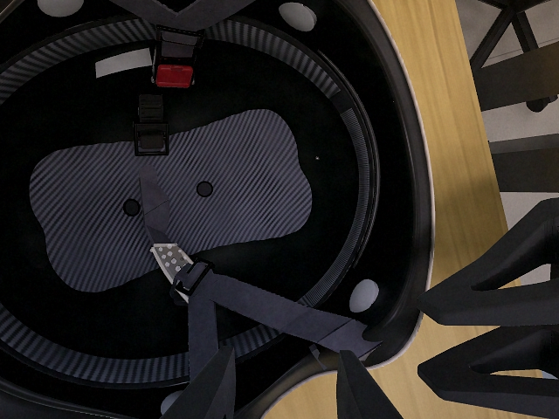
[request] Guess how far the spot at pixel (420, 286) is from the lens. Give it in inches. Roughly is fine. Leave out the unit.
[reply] 8
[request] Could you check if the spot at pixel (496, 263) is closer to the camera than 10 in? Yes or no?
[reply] Yes
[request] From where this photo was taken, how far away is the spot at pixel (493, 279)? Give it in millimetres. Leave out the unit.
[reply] 136
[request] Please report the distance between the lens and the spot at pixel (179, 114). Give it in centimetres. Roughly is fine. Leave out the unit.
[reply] 28
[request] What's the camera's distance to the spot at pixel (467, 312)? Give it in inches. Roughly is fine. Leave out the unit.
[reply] 5
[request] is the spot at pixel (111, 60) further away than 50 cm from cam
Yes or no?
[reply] No
